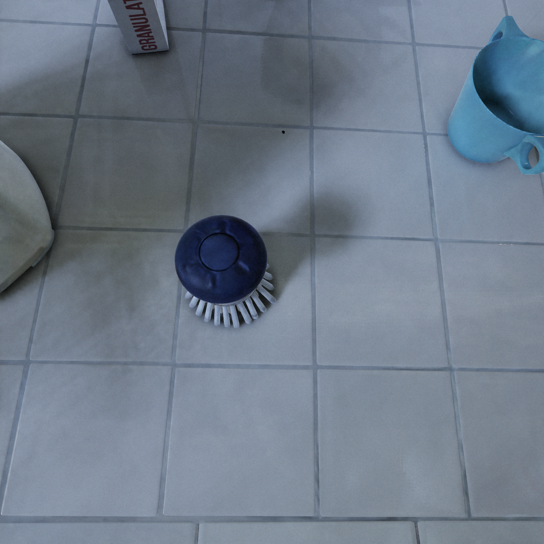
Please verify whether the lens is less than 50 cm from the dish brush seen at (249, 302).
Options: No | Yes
Yes
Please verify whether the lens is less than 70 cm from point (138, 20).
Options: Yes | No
Yes
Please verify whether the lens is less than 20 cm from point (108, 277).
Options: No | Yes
No
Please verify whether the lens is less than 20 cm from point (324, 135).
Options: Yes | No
No
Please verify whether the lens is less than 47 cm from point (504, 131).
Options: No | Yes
Yes
